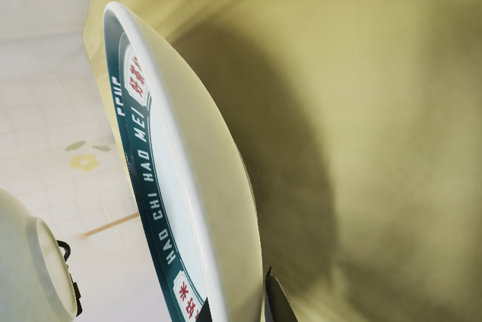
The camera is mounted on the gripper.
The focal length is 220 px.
**Teleop check — nudging the hand 2 cm forward, would it still be short of point (270, 39)?**
Yep.

**How far above or below the gripper's pointing line is point (292, 96) in the wrist camera image?**
Up 7.5 cm.

**Do we move right or left to line up with point (216, 71)?**
Left.

**Compute the x-y correction (gripper frame, no approach) needed to point the gripper at point (270, 39).**
Right 1.5 cm, then up 9.5 cm.

**How far back from the lens is point (292, 96)?**
8.8 cm.

**From the end effector's own viewpoint, up or down to point at point (216, 71)?**
Up.

